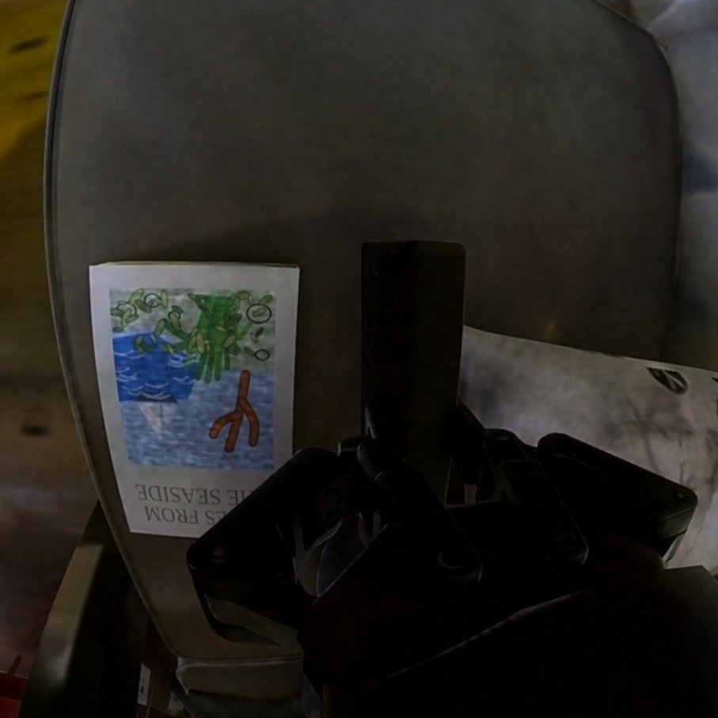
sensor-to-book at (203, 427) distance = 23.3cm
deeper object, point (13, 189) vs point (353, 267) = point (13, 189)
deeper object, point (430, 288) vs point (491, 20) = point (491, 20)
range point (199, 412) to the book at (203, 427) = 1.0cm
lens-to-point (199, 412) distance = 23.0cm
